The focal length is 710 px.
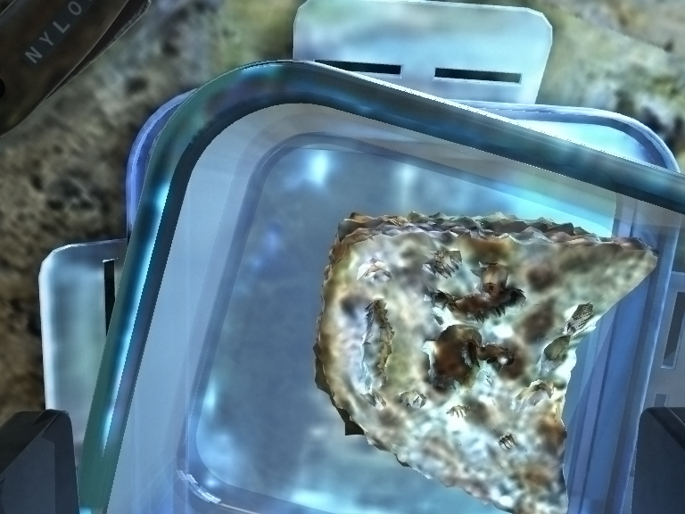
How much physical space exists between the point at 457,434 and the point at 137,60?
0.469ft

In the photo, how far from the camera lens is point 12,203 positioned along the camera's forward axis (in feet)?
0.734

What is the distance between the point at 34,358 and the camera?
0.238 m

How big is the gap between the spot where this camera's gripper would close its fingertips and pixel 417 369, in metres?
0.078

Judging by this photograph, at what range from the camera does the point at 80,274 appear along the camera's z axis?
0.705ft

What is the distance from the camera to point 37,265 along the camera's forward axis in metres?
0.229

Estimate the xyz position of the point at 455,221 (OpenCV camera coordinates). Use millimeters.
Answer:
(31, -10, 199)

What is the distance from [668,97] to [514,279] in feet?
0.268

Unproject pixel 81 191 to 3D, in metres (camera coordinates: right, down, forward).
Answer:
(-0.081, -0.020, 0.223)

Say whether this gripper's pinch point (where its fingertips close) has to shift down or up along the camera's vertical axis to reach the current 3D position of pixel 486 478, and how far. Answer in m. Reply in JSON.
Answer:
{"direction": "down", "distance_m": 0.035}

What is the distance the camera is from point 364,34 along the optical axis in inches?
7.80

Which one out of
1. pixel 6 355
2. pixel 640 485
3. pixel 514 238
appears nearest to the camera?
pixel 640 485

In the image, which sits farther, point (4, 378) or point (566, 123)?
point (4, 378)

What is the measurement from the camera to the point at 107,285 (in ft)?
0.760

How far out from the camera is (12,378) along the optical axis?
9.47 inches

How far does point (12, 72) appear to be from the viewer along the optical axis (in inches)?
7.83

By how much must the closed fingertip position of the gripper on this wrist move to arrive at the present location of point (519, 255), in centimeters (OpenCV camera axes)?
(4.5, -2.9, 6.7)

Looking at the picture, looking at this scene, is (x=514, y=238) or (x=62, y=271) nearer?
(x=514, y=238)

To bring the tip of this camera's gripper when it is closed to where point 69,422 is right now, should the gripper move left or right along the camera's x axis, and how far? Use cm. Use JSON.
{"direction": "left", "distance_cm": 4.1}

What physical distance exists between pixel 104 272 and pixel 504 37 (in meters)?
0.142

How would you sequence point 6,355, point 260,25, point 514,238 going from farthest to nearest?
point 6,355, point 260,25, point 514,238

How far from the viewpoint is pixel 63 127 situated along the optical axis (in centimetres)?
21.7

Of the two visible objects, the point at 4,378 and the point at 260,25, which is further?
the point at 4,378

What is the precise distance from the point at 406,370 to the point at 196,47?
0.367 ft

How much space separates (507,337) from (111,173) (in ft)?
0.422

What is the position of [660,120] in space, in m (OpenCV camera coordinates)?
(0.097, -0.042, 0.219)

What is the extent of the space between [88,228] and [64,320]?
30 millimetres
